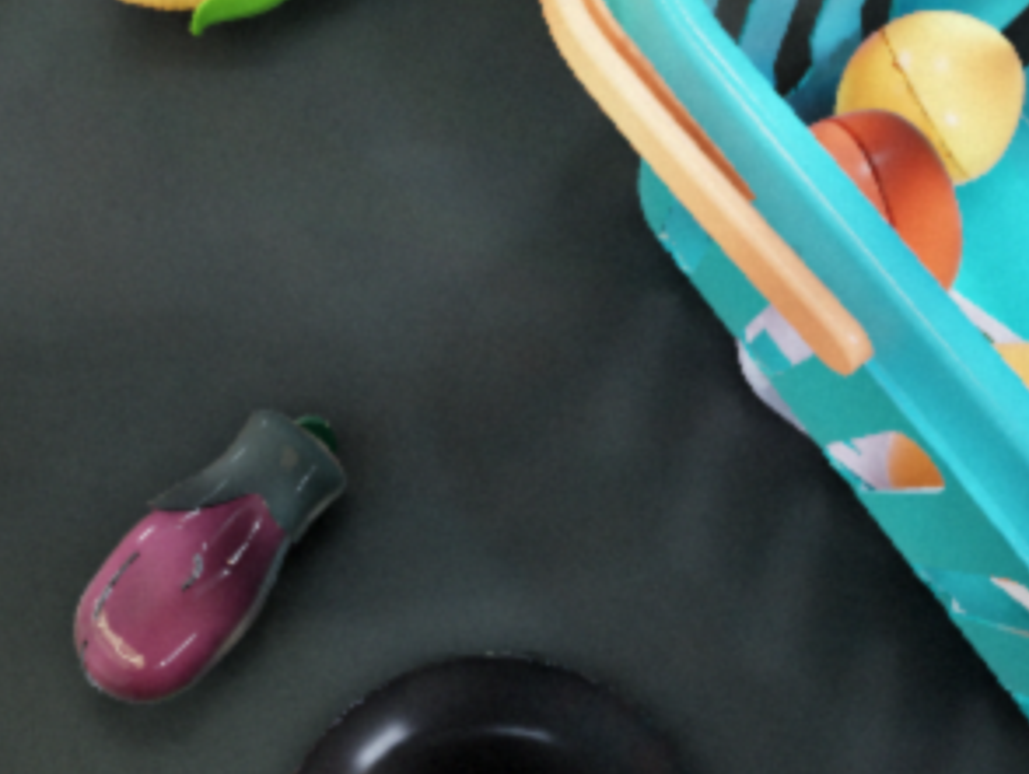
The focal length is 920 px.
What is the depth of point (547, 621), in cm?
23.6
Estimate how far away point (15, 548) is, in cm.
24.1
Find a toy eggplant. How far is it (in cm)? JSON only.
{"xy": [148, 649], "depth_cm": 20.2}
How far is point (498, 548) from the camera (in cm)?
24.1
